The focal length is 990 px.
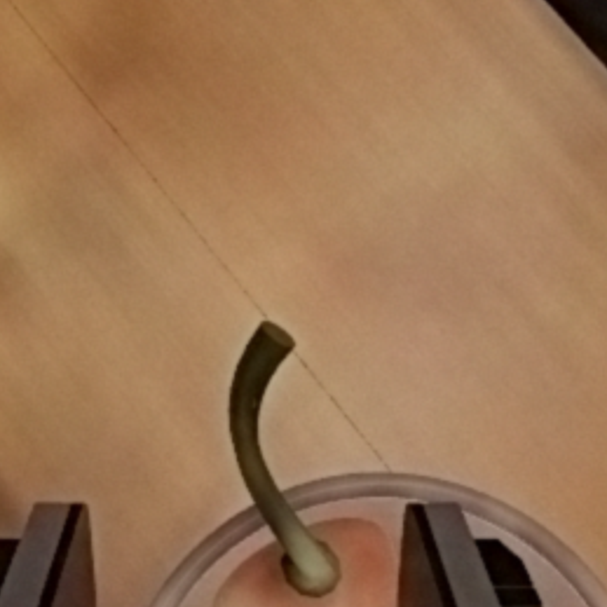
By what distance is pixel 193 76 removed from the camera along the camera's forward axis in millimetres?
359

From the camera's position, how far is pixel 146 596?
0.309 m

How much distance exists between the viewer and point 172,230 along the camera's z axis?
34.3cm

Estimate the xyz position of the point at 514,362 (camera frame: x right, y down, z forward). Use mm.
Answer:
(70, 20, 337)

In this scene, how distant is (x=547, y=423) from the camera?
1.087 ft

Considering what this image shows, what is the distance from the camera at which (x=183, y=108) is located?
1.167 feet

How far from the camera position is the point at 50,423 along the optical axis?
32.3cm

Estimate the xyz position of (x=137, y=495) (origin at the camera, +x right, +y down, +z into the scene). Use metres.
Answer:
(-0.055, 0.063, 0.317)

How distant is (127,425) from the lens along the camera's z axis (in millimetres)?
324

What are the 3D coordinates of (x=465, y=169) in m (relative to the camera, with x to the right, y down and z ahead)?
(0.055, -0.045, 0.355)

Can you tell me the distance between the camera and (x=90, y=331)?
33.2 cm

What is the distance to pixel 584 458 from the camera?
0.329m
